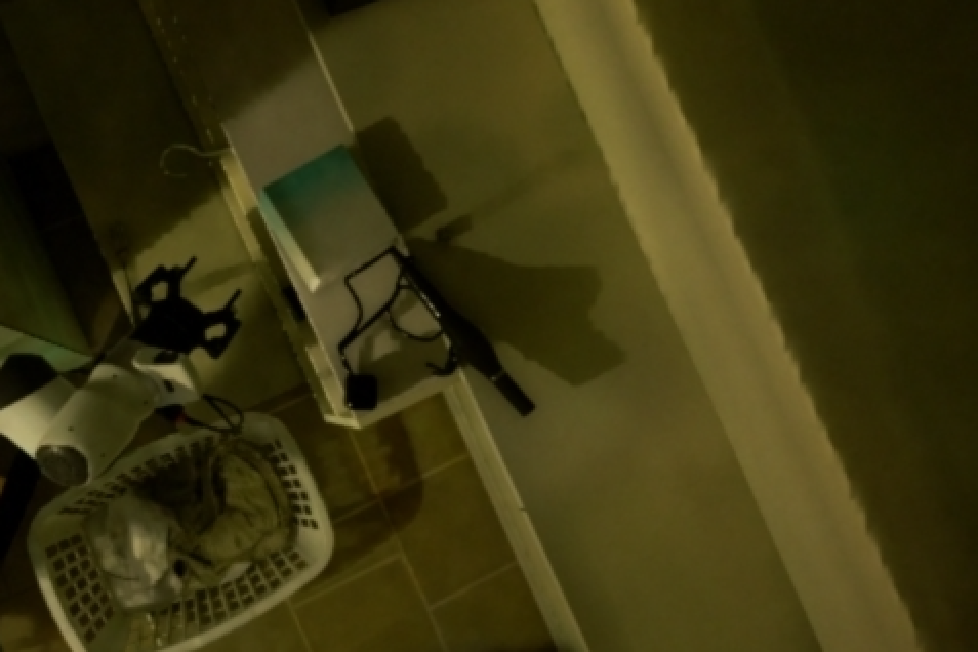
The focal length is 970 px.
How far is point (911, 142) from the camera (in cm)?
77.0
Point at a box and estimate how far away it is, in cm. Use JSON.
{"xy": [322, 218], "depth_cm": 113.4}
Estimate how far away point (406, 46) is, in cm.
120.0
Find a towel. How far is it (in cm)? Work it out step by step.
Pixel: (226, 540)
Opposite edges: (205, 460), (242, 571)
Size in pixels = sqrt((242 - 205)^2 + (571 - 460)^2) = 117 px
True size ≈ 27.8 cm
Distance from the camera = focal length * true size / size in pixels = 970 * 27.8 / 117 = 230.5 cm
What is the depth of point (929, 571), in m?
0.967
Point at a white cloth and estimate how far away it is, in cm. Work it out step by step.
Pixel: (134, 542)
Opposite edges: (120, 557), (167, 510)
Size in pixels = sqrt((167 - 120)^2 + (557 - 510)^2) = 66 px
True size ≈ 15.0 cm
Distance from the camera = focal length * true size / size in pixels = 970 * 15.0 / 66 = 220.5 cm
